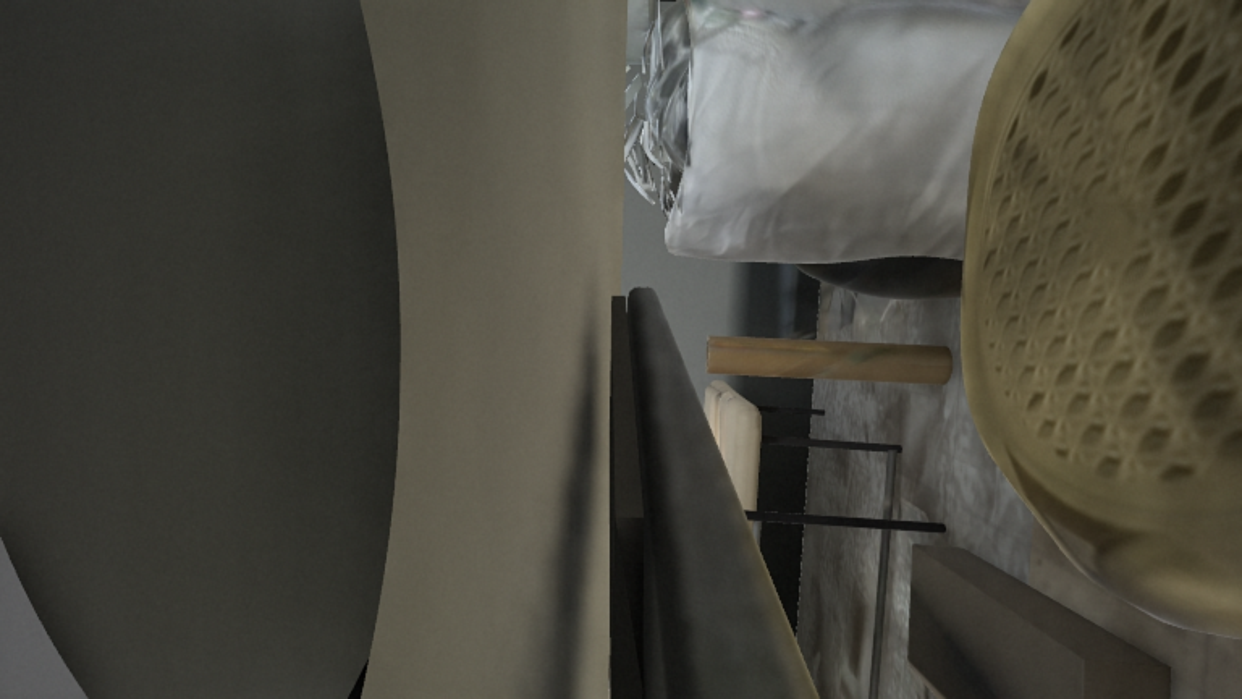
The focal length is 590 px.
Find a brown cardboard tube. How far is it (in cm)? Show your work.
Location: (912, 369)
Edge pixels: (707, 354), (952, 365)
Apparent size = sqrt((952 - 707)^2 + (365 - 354)^2) = 245 px
Real size: about 54.0 cm
Depth = focal length * real size / apparent size = 590 * 54.0 / 245 = 130.0 cm
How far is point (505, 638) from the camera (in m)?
0.029
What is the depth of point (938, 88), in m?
0.664
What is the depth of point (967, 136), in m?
0.666
